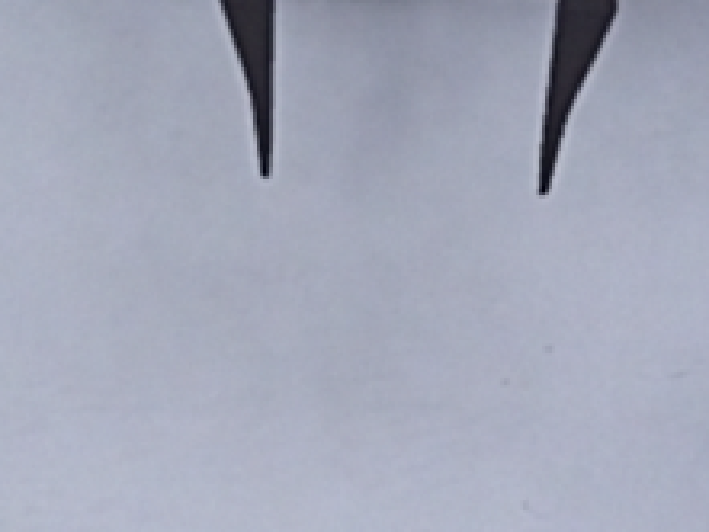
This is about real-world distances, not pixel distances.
How far apart, point to point, are point (x=389, y=485) and point (x=559, y=530)? approx. 0.07 meters
Point (x=49, y=306) is how far from the camera? approx. 2.05 meters
Less than 4 meters between the lens and point (x=389, y=485)? yes
How far away does point (x=219, y=149) sit from the point where this was shot? approx. 2.07 meters
Depth to point (x=495, y=501), please. approx. 2.03 meters
Estimate depth: point (x=396, y=52). approx. 2.09 meters
Camera-to-point (x=376, y=495) range? approx. 2.03 meters
